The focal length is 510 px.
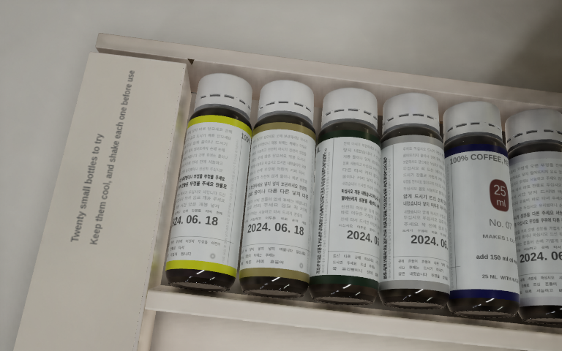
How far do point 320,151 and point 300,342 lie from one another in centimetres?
6.9

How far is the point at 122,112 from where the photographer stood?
0.179 m

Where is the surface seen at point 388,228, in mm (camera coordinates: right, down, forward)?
(37, 18, 177)

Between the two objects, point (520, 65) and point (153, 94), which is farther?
point (520, 65)

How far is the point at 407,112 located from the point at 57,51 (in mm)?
148

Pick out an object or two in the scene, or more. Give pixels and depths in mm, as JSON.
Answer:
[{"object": "small white bottle", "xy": [343, 269], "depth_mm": 166}]

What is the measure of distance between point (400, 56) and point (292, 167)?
0.086 m

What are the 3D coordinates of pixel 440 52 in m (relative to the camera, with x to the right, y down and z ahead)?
(0.072, -0.055, 0.229)

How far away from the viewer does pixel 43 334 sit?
0.152 meters

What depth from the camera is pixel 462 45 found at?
231 mm

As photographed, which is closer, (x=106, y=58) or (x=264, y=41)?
(x=106, y=58)

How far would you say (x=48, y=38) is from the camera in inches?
8.62

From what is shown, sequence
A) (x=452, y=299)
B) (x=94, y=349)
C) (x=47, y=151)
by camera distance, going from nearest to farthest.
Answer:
(x=94, y=349), (x=452, y=299), (x=47, y=151)

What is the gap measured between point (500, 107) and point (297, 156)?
3.28 inches

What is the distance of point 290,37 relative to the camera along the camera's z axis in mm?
227

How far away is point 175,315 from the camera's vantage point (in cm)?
18.2

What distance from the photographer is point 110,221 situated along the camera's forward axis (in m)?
0.165

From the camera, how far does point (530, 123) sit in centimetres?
19.3
